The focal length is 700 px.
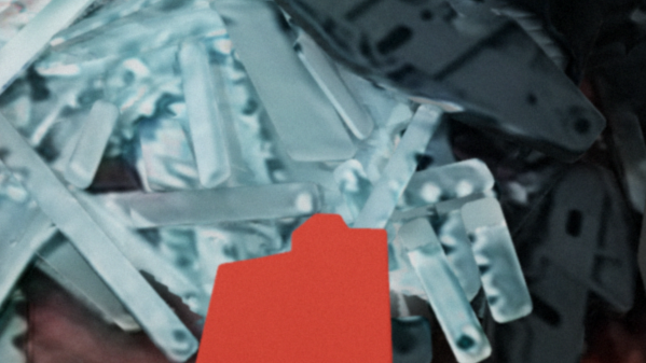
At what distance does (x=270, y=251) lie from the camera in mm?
234

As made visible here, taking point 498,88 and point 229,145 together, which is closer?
point 498,88

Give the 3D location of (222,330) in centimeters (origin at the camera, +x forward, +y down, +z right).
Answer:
(11.0, 2.3, -1.6)

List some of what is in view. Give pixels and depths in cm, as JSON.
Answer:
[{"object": "dark angular plate", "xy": [589, 214], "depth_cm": 22.4}, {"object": "translucent strip", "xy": [205, 126], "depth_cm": 24.0}]

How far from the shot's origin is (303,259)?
0.123m

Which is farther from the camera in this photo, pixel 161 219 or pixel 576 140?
pixel 161 219

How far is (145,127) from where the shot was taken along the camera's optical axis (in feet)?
0.844

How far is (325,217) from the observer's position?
0.132 meters

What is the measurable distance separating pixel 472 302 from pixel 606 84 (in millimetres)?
101

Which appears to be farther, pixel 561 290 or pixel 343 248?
pixel 561 290

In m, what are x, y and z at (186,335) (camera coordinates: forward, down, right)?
(0.222, 0.048, -0.043)

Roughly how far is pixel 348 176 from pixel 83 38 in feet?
0.394

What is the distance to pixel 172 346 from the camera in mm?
221

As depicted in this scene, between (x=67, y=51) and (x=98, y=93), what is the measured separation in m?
0.020

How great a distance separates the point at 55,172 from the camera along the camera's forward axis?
0.250 metres

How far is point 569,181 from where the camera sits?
22.9 centimetres

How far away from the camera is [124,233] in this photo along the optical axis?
23.9 cm

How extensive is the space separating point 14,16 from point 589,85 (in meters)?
0.221
